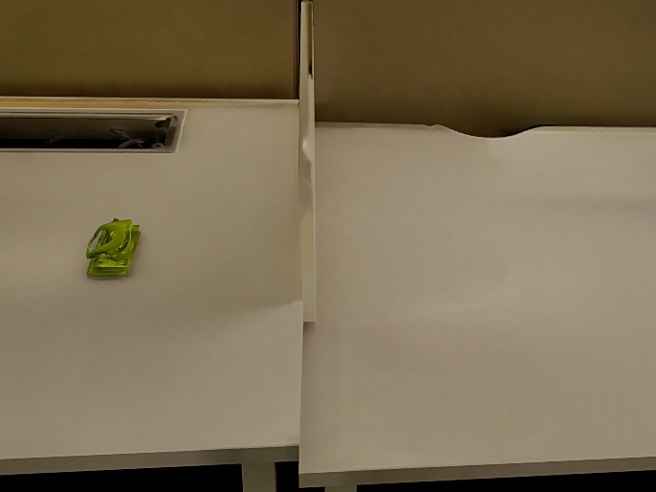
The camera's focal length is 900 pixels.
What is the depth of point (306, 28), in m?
1.42
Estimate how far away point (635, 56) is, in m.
1.73
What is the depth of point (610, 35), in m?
1.69
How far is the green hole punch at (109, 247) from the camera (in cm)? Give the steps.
Physical size ≈ 6.4 cm
Edge pixels: (89, 241), (133, 255)
Apparent size = √((133 - 89)² + (255 - 241)²) = 46 px
Distance = focal length · physical size / apparent size = 900 · 6.4 / 46 = 125.2 cm
